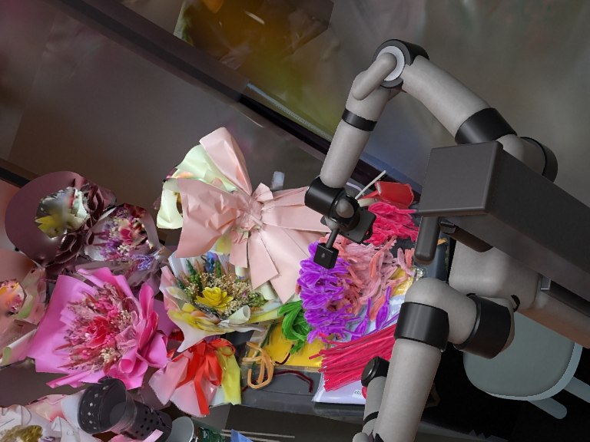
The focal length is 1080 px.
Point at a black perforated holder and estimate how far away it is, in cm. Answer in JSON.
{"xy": [96, 412], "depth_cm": 304.8}
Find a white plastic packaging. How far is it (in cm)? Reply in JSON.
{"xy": [341, 395], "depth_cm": 260.6}
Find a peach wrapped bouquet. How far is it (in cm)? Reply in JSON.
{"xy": [283, 229], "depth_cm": 279.0}
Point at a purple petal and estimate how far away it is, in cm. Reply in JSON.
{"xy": [310, 277], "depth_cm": 264.5}
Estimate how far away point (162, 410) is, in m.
3.394
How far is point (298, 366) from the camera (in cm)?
278.7
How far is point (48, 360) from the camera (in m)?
3.110
